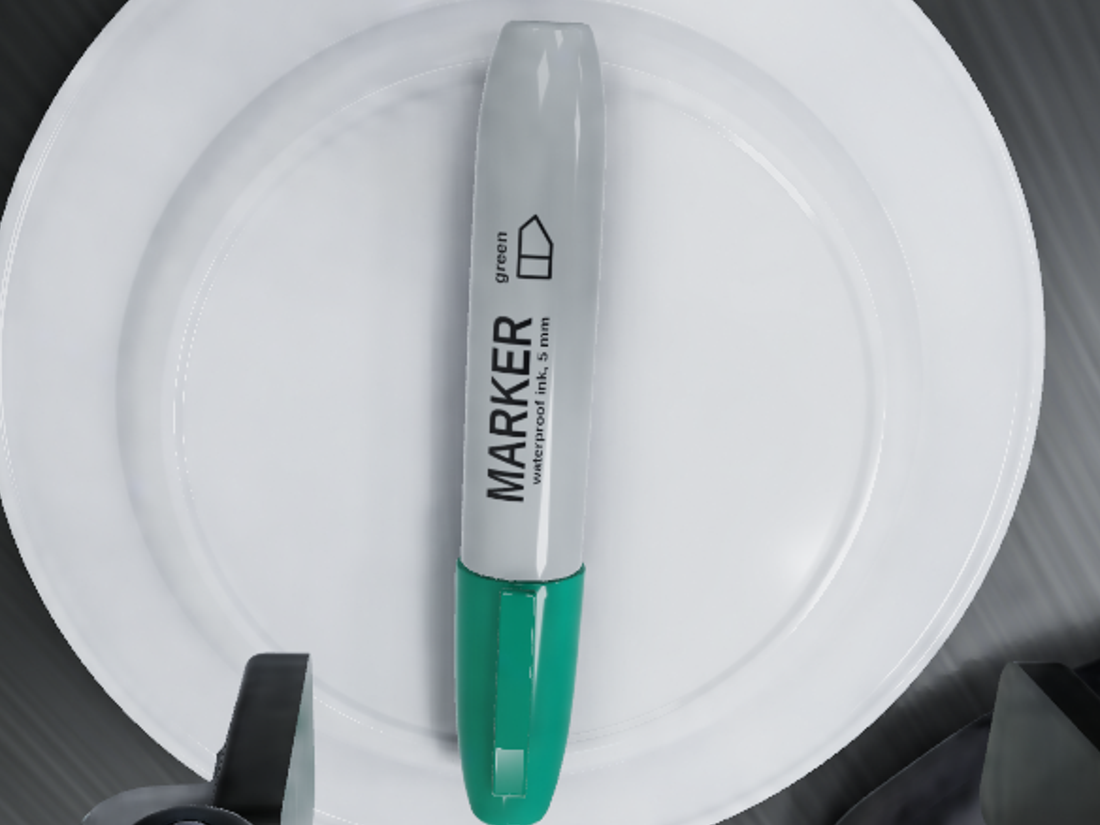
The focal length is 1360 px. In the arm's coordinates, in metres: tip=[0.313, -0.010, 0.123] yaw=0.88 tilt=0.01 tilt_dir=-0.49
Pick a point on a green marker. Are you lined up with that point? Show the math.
Green marker: pixel (520, 121)
Going straight down, the gripper lands at: (582, 518)
Error right in the picture ≈ -0.013 m
Error up in the picture ≈ 0.063 m
Picture right, in the arm's axes = (cos(yaw), sin(yaw)) = (cos(0.88), sin(0.88)) = (0.637, 0.771)
Picture up, in the arm's axes = (-sin(yaw), cos(yaw)) = (-0.771, 0.637)
Move = error right × picture right + error up × picture up = -0.013 × (0.637, 0.771) + 0.063 × (-0.771, 0.637) = (-0.057, 0.030) m
New position = tip + move = (0.313, -0.010) + (-0.057, 0.030) = (0.256, 0.020) m
Distance to move = √((-0.057)² + 0.030²) = 0.064 m
Lined up (within 0.02 m)? 0.064 ≥ 0.02, so no
